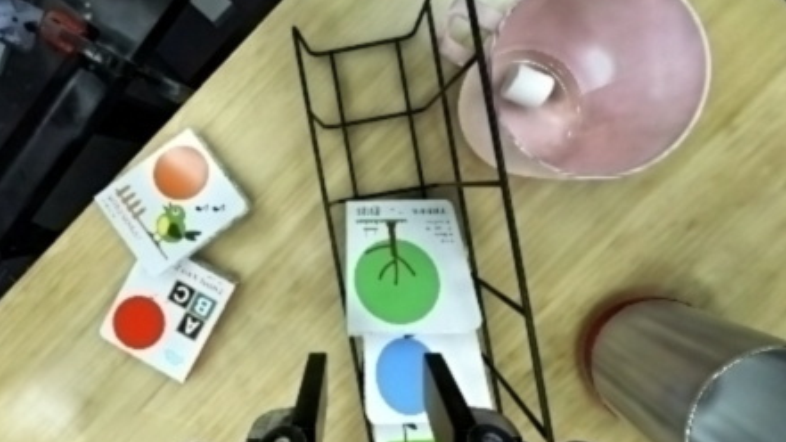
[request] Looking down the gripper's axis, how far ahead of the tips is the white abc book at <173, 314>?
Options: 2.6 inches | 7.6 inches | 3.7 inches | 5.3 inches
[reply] 5.3 inches
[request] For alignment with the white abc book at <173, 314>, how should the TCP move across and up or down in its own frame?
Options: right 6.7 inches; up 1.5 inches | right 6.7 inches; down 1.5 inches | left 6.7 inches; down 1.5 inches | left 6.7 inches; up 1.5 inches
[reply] left 6.7 inches; down 1.5 inches
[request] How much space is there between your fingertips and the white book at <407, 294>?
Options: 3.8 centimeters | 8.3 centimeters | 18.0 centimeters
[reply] 8.3 centimeters
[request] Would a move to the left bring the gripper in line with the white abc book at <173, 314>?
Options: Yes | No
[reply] Yes
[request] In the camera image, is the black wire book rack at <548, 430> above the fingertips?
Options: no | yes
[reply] no
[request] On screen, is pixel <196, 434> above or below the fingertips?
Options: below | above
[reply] below
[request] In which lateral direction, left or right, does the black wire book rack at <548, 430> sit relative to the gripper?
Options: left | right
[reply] right
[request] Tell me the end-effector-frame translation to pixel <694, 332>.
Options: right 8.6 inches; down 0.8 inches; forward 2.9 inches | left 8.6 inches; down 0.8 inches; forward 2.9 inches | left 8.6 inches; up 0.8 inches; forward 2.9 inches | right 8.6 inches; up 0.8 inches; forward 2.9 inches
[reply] right 8.6 inches; down 0.8 inches; forward 2.9 inches
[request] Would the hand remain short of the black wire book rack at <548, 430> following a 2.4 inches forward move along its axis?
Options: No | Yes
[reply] No
